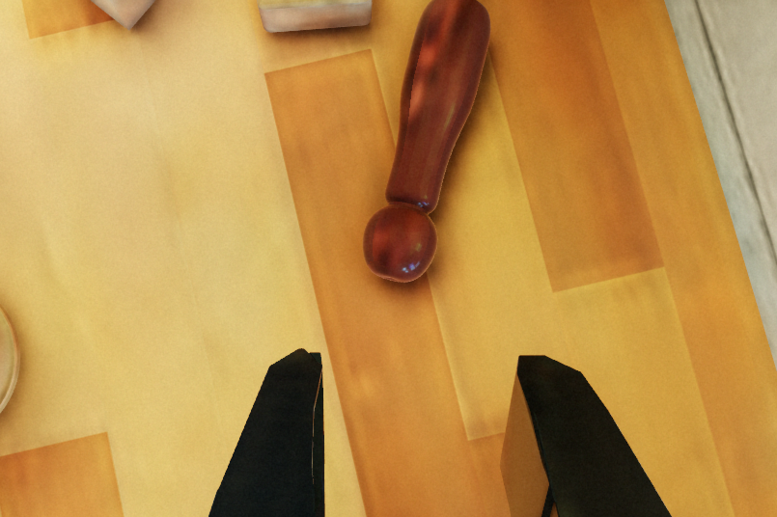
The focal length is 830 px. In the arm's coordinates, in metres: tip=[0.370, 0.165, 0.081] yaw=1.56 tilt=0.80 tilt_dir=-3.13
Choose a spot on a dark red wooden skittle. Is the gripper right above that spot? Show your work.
Dark red wooden skittle: pixel (431, 122)
Going straight down, the gripper lands at: (399, 402)
Error right in the picture ≈ 0.008 m
Error up in the picture ≈ 0.068 m
Picture right, in the arm's axes = (cos(yaw), sin(yaw)) = (cos(1.56), sin(1.56)) = (0.011, 1.000)
Picture up, in the arm's axes = (-sin(yaw), cos(yaw)) = (-1.000, 0.011)
Move = error right × picture right + error up × picture up = 0.008 × (0.011, 1.000) + 0.068 × (-1.000, 0.011) = (-0.068, 0.009) m
New position = tip + move = (0.370, 0.165) + (-0.068, 0.009) = (0.302, 0.174) m
Distance to move = √((-0.068)² + 0.009²) = 0.069 m
Lined up (within 0.02 m)? 0.069 ≥ 0.02, so no
